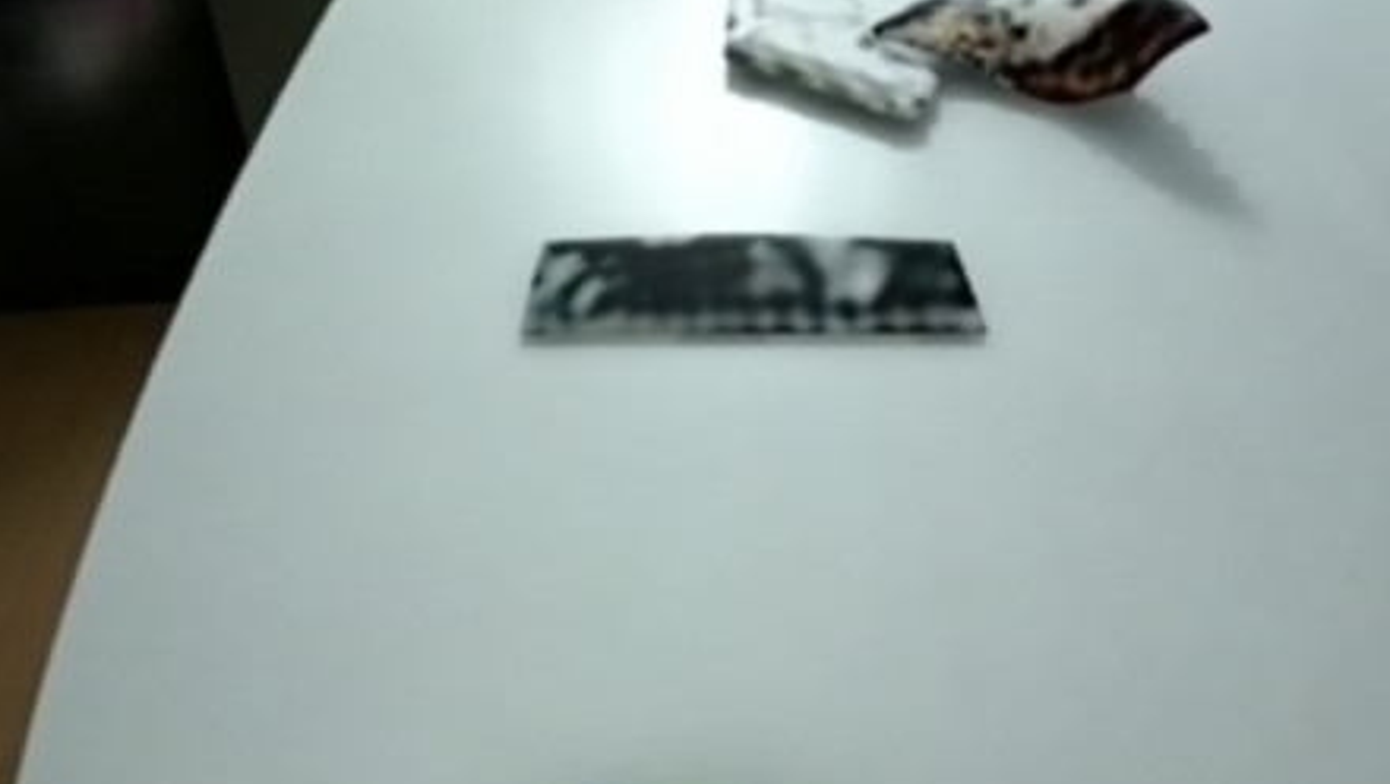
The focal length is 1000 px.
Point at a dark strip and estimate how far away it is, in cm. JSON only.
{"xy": [750, 273], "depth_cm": 24.5}
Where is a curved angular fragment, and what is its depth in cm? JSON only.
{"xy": [1116, 33], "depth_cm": 29.1}
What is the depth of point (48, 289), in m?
1.327
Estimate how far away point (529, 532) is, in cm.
19.7
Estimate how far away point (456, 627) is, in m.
0.183
